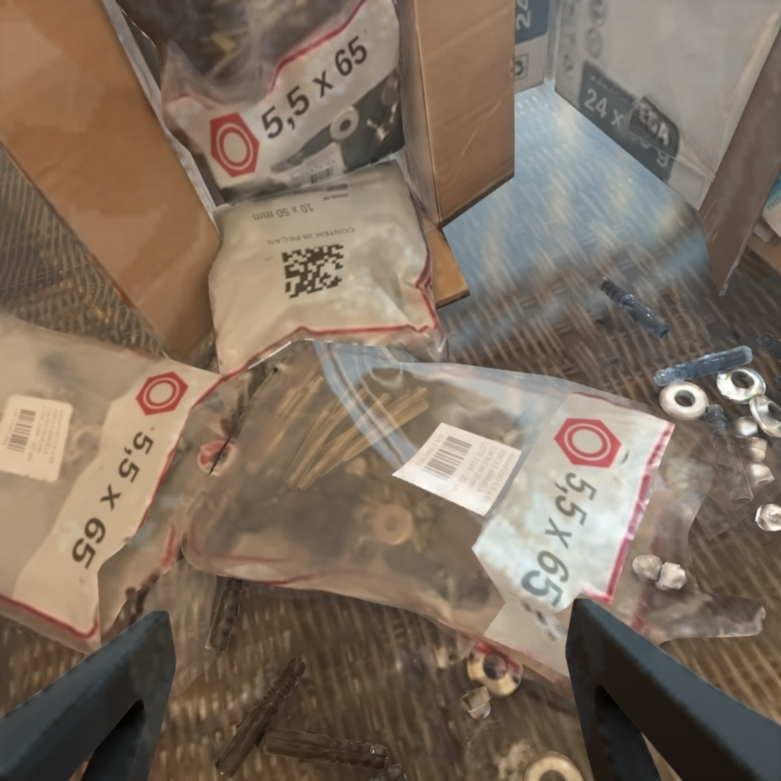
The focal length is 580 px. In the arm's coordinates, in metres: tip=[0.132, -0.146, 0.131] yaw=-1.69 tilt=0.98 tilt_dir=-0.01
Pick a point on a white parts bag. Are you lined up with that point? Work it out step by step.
White parts bag: pixel (273, 261)
Spot straight below the gripper: (440, 712)
Offset right in the picture ≈ -0.079 m
Offset up in the picture ≈ 0.221 m
Picture right, in the arm's axes = (cos(yaw), sin(yaw)) = (cos(-1.69), sin(-1.69)) = (-0.119, -0.993)
Picture up, in the arm's axes = (-sin(yaw), cos(yaw)) = (0.993, -0.119)
Move = offset right × picture right + offset up × picture up = -0.079 × (-0.119, -0.993) + 0.221 × (0.993, -0.119) = (0.229, 0.052) m
New position = tip + move = (0.132, -0.146) + (0.229, 0.052) = (0.361, -0.094) m
Distance to move = √(0.229² + 0.052²) = 0.235 m
Lined up (within 0.02 m)? 0.235 ≥ 0.02, so no
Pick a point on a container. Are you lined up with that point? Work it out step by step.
Container: pixel (666, 134)
Spot straight below the gripper: (440, 712)
Offset right in the picture ≈ 0.169 m
Offset up in the picture ≈ 0.325 m
Picture right, in the arm's axes = (cos(yaw), sin(yaw)) = (cos(-1.69), sin(-1.69)) = (-0.119, -0.993)
Picture up, in the arm's axes = (-sin(yaw), cos(yaw)) = (0.993, -0.119)
Move = offset right × picture right + offset up × picture up = 0.169 × (-0.119, -0.993) + 0.325 × (0.993, -0.119) = (0.303, -0.206) m
New position = tip + move = (0.132, -0.146) + (0.303, -0.206) = (0.435, -0.352) m
Distance to move = √(0.303² + (-0.206)²) = 0.366 m
Lined up (within 0.02 m)? 0.366 ≥ 0.02, so no
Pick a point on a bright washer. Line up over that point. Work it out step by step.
Bright washer: pixel (670, 403)
Spot straight below the gripper: (440, 712)
Offset right in the picture ≈ 0.132 m
Offset up in the picture ≈ 0.143 m
Picture right, in the arm's axes = (cos(yaw), sin(yaw)) = (cos(-1.69), sin(-1.69)) = (-0.119, -0.993)
Picture up, in the arm's axes = (-sin(yaw), cos(yaw)) = (0.993, -0.119)
Move = offset right × picture right + offset up × picture up = 0.132 × (-0.119, -0.993) + 0.143 × (0.993, -0.119) = (0.126, -0.148) m
New position = tip + move = (0.132, -0.146) + (0.126, -0.148) = (0.258, -0.294) m
Distance to move = √(0.126² + (-0.148)²) = 0.194 m
Lined up before moving (within 0.02 m)? 0.194 ≥ 0.02, so no
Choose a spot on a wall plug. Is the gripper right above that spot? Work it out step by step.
Wall plug: pixel (738, 358)
Spot straight below the gripper: (440, 712)
Offset right in the picture ≈ 0.174 m
Offset up in the picture ≈ 0.166 m
Picture right, in the arm's axes = (cos(yaw), sin(yaw)) = (cos(-1.69), sin(-1.69)) = (-0.119, -0.993)
Picture up, in the arm's axes = (-sin(yaw), cos(yaw)) = (0.993, -0.119)
Move = offset right × picture right + offset up × picture up = 0.174 × (-0.119, -0.993) + 0.166 × (0.993, -0.119) = (0.144, -0.193) m
New position = tip + move = (0.132, -0.146) + (0.144, -0.193) = (0.276, -0.339) m
Distance to move = √(0.144² + (-0.193)²) = 0.241 m
Lined up (within 0.02 m)? 0.241 ≥ 0.02, so no
